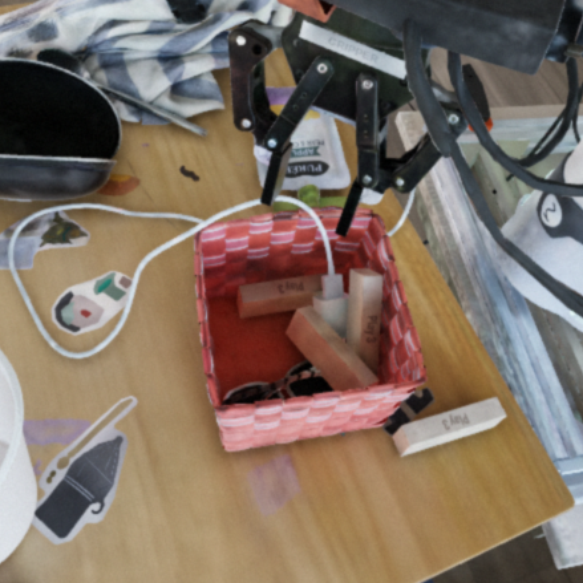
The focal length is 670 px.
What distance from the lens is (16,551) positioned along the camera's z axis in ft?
1.366

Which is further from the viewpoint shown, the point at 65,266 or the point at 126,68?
the point at 126,68

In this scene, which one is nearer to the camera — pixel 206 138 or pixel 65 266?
pixel 65 266

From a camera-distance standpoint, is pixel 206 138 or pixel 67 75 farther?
pixel 206 138

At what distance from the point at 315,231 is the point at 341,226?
72mm

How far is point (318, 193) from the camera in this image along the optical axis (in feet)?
1.834

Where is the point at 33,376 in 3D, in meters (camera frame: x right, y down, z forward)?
(-0.176, 0.055, 0.468)

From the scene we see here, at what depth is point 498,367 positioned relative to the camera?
781 mm

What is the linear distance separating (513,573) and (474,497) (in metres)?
1.031

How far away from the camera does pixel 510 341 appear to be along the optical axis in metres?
0.757

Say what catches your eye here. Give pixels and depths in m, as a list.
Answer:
- small wooden stacking block (437,430): 0.462 m
- black glasses case (27,106): 0.565 m

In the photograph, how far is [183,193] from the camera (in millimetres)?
559

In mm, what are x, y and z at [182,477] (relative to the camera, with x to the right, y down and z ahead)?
(-70, 117, 450)

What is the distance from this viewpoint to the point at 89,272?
51.1 centimetres

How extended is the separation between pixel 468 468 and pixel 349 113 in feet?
0.863

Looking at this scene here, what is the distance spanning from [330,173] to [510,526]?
30.2 cm

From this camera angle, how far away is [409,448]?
459 mm

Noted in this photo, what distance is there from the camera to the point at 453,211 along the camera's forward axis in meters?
0.871
